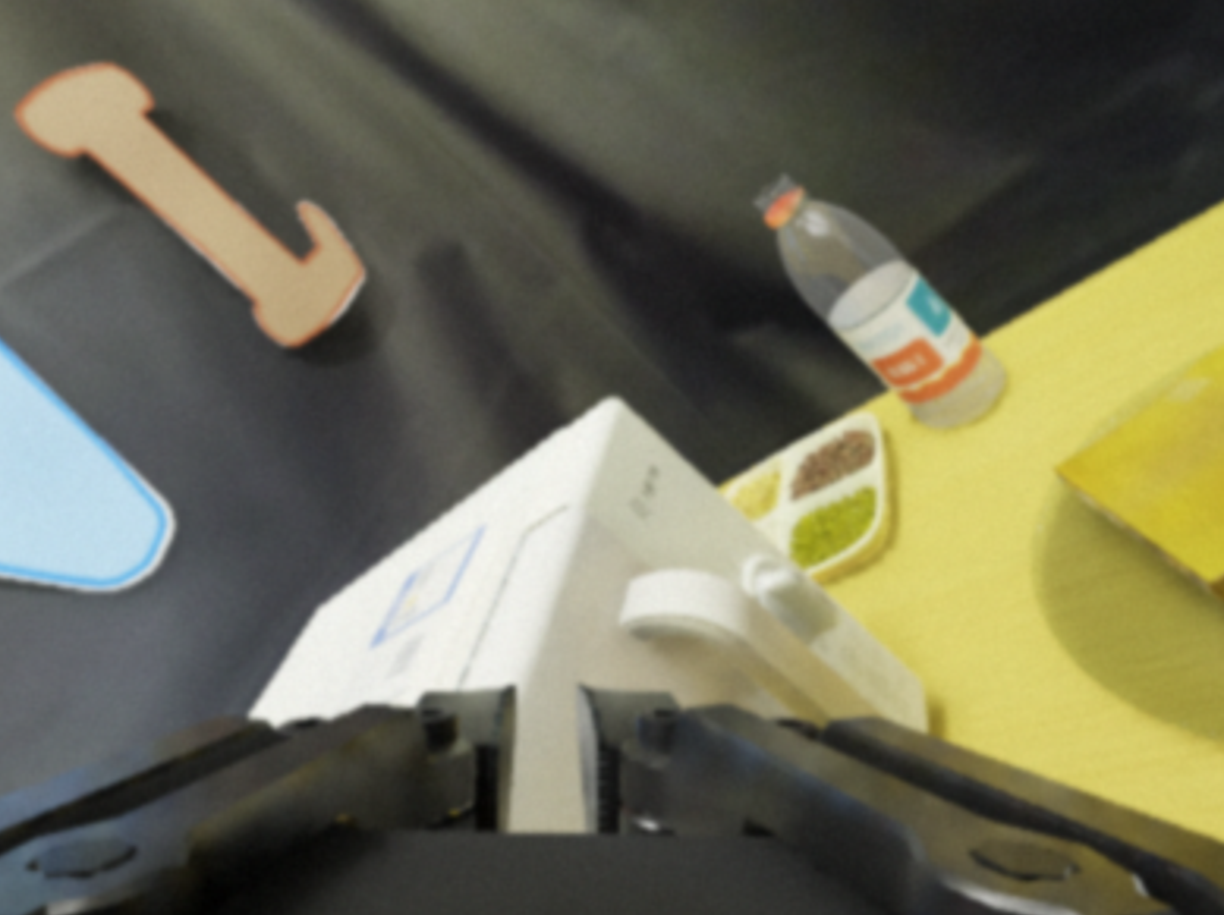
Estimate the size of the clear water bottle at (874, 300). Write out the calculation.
True span ≈ 22.1 cm
Edges: (764, 187), (981, 411)
Apparent span = √((981 - 764)² + (411 - 187)²) = 312 px
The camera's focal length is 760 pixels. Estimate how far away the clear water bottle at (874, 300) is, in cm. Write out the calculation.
Distance from the camera = focal length · true span / apparent span = 760 · 22.1 / 312 = 53.8 cm
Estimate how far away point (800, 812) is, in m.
0.06
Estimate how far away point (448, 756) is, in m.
0.08
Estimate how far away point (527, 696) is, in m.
0.23
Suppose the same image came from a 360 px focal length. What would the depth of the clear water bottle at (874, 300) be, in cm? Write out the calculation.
Distance from the camera = focal length · true span / apparent span = 360 · 22.1 / 312 = 25.5 cm
